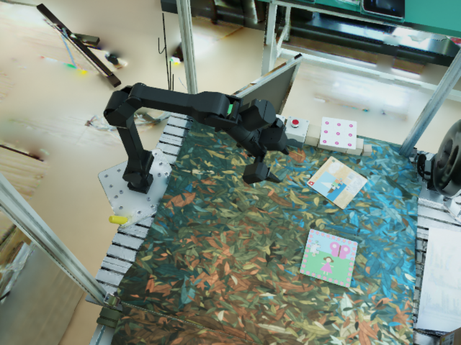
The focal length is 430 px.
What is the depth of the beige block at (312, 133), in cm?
143.3
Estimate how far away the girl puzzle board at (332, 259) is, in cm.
123.9
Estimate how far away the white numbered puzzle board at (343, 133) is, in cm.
146.2
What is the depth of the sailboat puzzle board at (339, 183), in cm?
141.7
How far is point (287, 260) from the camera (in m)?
1.27
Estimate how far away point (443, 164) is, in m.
1.35
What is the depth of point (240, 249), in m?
1.29
